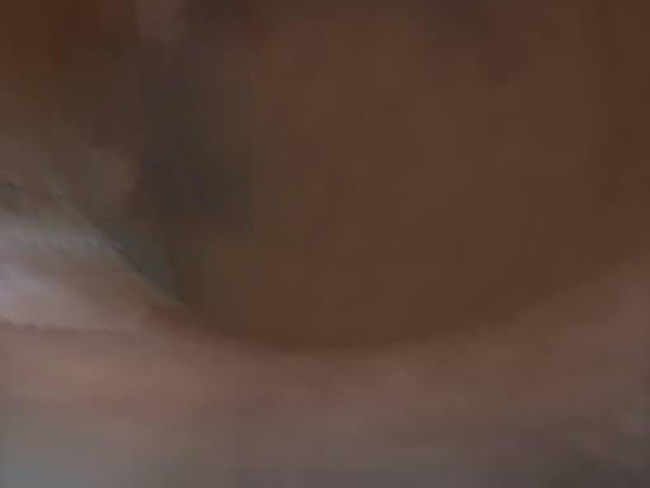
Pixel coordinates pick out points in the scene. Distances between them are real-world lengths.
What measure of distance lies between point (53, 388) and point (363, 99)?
6.17 inches

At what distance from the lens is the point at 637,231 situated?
0.121 m

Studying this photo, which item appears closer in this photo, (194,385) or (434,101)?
(194,385)

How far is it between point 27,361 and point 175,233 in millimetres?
102

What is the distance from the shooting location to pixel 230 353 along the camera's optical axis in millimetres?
130

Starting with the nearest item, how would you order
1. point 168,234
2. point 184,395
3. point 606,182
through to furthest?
1. point 184,395
2. point 606,182
3. point 168,234

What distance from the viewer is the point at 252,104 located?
19.1 centimetres

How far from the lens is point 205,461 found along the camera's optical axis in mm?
67

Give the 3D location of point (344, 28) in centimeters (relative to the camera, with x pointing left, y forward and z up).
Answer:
(-0.8, 19.2, 9.2)

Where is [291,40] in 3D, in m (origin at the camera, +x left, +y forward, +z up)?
(0.014, 0.192, 0.087)

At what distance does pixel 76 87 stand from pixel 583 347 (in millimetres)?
185

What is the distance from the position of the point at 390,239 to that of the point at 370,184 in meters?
0.024

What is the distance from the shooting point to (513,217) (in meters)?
0.173

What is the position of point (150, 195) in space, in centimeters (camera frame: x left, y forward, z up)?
(6.9, 17.7, 1.9)

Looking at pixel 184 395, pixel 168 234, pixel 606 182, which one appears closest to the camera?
pixel 184 395

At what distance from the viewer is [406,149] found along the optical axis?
7.44 inches

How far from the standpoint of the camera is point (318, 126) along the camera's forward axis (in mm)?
190

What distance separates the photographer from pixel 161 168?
18.3 centimetres

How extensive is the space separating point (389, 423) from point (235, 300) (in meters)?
0.095

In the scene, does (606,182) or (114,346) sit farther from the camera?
(606,182)

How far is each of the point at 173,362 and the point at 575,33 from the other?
18.3cm

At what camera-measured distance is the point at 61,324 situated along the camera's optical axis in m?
0.095

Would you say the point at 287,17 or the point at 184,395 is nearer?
the point at 184,395
